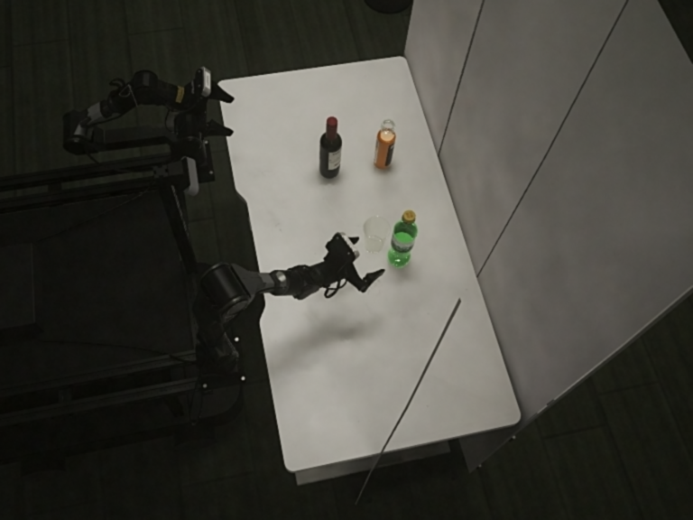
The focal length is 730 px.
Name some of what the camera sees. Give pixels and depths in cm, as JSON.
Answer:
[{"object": "green soda bottle", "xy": [398, 254], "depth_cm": 190.4}, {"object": "orange juice bottle", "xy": [385, 145], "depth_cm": 200.8}, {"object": "wine bottle", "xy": [329, 171], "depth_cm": 205.3}, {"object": "transparent cup", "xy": [375, 241], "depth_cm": 191.4}]

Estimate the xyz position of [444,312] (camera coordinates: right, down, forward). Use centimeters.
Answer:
(26.0, 14.0, 193.0)

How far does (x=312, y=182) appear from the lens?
2.086 metres

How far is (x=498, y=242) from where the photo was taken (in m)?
1.775

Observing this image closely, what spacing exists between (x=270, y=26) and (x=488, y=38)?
191.9 centimetres

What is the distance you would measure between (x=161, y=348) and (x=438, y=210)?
845mm

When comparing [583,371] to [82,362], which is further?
[82,362]

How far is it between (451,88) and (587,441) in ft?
4.557

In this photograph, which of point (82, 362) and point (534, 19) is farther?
point (82, 362)

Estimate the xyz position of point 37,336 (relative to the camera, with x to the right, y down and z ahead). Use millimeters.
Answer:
(-788, 194, 1852)

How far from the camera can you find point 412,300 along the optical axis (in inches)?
76.44

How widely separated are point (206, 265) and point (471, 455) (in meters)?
1.112

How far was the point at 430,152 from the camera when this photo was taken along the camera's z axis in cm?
215.4

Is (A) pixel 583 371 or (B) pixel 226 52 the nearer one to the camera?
(A) pixel 583 371

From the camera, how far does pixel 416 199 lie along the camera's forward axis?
2080 millimetres

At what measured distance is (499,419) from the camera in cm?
181.2

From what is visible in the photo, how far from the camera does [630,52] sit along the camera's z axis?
1.096 meters

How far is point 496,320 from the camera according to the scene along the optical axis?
6.197 ft
